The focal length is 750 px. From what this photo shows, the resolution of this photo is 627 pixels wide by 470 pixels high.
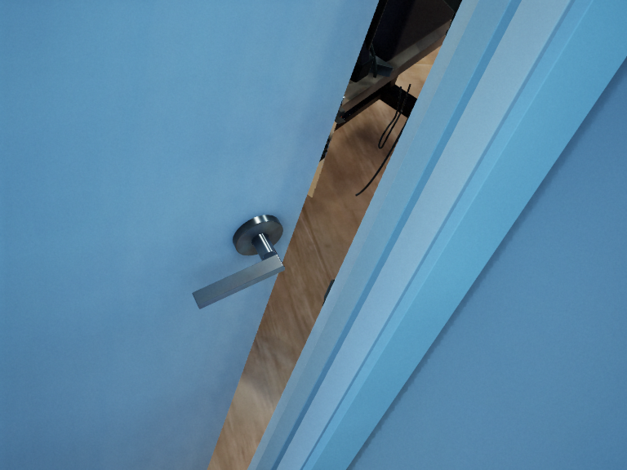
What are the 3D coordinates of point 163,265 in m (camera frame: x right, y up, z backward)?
(-0.184, -0.038, -0.924)

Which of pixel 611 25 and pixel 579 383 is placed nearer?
pixel 611 25

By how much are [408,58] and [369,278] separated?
1048 millimetres

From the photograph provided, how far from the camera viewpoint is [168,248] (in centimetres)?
90.2

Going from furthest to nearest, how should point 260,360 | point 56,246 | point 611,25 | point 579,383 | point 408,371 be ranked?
point 260,360
point 408,371
point 56,246
point 579,383
point 611,25

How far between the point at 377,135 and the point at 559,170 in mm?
2081

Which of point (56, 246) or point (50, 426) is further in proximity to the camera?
point (50, 426)

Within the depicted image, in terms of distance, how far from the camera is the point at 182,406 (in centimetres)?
125.5

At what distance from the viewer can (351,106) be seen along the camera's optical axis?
62.77 inches

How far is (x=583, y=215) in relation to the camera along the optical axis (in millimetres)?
617

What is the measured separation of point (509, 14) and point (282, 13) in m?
0.229

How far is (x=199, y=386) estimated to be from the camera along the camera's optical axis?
1.226m

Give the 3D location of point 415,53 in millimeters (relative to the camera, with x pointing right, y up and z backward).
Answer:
(239, 423, -1748)

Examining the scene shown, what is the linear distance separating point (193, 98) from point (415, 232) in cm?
25.3

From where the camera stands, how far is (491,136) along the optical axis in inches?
23.62

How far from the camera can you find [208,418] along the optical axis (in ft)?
4.396

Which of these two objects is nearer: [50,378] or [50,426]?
[50,378]

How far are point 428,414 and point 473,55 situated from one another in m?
0.441

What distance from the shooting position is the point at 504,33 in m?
0.577

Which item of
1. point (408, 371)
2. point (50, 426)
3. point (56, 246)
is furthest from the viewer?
point (50, 426)

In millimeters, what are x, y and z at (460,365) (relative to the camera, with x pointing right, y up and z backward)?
(156, -139, -797)

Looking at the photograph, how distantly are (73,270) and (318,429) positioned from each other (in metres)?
0.373

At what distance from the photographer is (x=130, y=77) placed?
679 mm
